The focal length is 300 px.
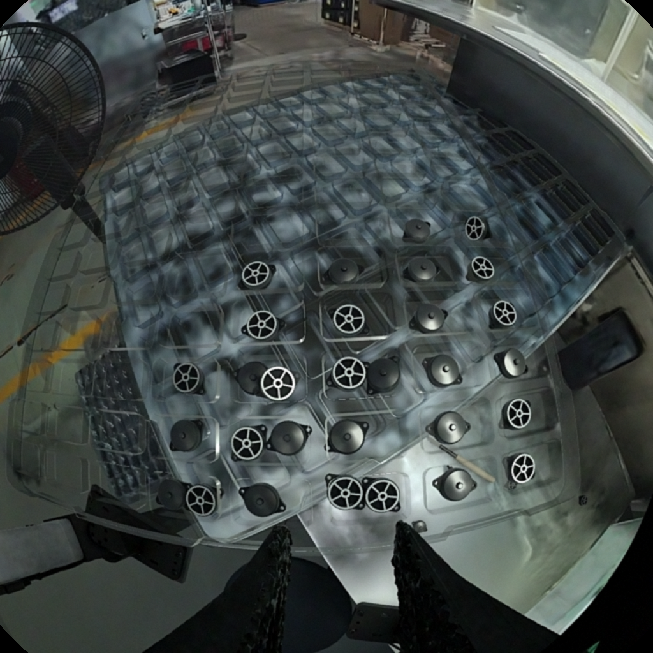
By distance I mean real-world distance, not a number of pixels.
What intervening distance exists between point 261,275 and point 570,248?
0.291 metres

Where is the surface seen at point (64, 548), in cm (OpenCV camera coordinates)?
(-29.3, 24.8, 18.2)

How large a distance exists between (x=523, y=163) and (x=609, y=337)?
0.293 metres

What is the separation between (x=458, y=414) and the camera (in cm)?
15.2

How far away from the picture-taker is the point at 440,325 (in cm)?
17.1

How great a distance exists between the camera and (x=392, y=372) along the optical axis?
15.8 centimetres

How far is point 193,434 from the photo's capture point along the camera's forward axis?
0.149 m

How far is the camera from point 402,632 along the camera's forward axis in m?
0.061

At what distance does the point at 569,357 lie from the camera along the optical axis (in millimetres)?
402

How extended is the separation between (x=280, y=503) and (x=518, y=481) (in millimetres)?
135

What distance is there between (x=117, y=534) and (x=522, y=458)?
0.461 meters

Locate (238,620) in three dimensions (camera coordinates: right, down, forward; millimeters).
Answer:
(-18, 60, 40)

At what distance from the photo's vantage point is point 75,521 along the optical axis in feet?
0.727

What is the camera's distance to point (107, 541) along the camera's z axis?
0.247 meters

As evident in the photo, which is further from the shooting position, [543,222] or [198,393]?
[543,222]

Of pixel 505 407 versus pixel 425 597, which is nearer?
pixel 425 597

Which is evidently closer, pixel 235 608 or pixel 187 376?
pixel 235 608
